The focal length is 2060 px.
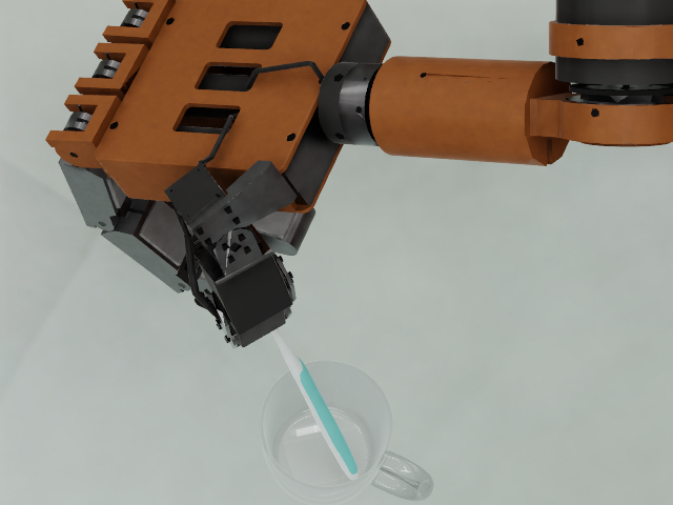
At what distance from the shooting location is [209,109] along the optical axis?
1093 mm

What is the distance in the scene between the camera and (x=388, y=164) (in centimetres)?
137.1

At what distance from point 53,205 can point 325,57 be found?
1.165 feet

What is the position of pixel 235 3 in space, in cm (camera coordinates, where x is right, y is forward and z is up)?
(-5.5, 111.2, 13.4)

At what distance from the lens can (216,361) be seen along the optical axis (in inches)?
52.09

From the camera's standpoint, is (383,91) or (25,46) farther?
(25,46)

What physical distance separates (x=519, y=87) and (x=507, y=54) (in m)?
0.432

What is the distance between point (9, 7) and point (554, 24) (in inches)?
21.84

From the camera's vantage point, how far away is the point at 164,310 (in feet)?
4.373

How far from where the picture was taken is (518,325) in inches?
52.69

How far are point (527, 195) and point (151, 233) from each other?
0.306m

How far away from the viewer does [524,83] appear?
3.196ft

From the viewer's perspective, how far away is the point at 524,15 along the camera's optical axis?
1.410 m

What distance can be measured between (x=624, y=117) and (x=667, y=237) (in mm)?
437

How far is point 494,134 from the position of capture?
982 millimetres

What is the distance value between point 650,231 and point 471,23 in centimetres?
18.9

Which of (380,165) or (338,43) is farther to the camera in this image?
(380,165)

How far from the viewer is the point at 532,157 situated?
0.979 metres

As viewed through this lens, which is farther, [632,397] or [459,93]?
[632,397]

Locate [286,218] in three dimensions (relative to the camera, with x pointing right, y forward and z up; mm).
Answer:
(-29, 1188, 20)

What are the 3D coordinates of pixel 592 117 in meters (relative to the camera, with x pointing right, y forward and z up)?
(0.117, 0.943, 0.062)

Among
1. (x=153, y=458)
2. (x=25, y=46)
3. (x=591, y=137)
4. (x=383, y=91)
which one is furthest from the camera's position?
(x=25, y=46)

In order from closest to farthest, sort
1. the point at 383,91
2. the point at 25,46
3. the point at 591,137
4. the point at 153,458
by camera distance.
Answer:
the point at 591,137 → the point at 383,91 → the point at 153,458 → the point at 25,46
